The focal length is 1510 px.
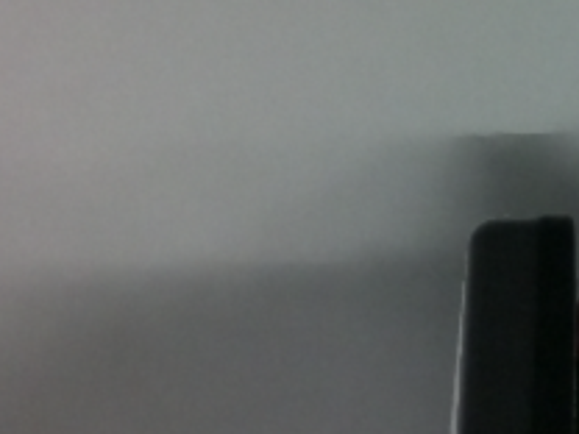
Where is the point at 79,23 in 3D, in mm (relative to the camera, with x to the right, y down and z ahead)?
(-15, -14, 111)

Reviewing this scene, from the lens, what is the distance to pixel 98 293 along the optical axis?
124mm

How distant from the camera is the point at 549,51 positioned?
0.107m

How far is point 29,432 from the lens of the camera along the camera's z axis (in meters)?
0.133

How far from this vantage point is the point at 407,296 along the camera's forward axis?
121 millimetres

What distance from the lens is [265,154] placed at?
0.378 ft

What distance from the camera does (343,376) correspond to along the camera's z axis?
4.95 inches

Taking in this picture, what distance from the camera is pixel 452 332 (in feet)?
0.400

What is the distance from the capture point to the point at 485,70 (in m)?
0.109

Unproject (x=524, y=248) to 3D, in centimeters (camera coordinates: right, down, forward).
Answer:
(1.5, 0.2, 9.4)

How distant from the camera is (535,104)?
0.110 m
